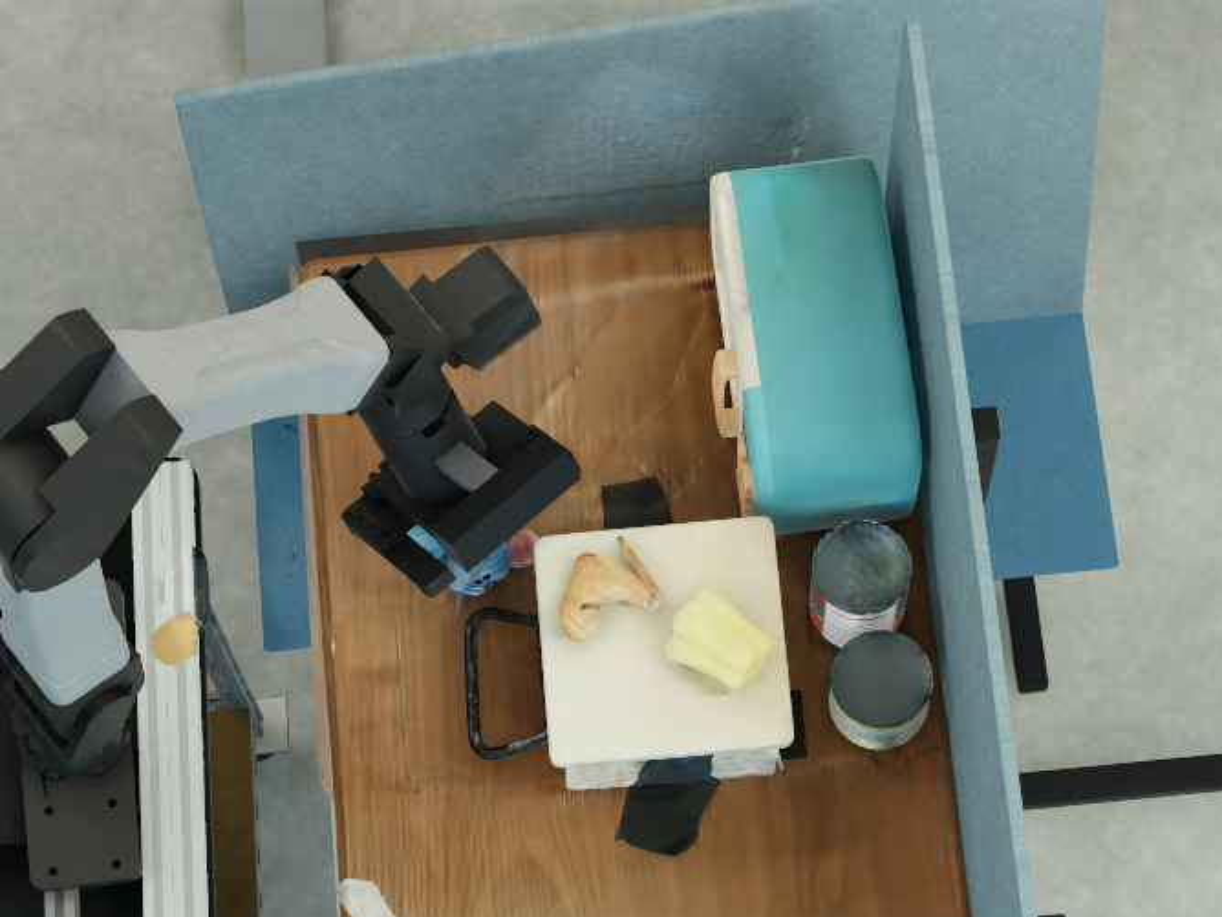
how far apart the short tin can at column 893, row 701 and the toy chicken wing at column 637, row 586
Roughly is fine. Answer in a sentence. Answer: The segment joining the short tin can at column 893, row 701 and the toy chicken wing at column 637, row 586 has a length of 0.2 m.
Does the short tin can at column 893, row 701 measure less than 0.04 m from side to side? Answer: no
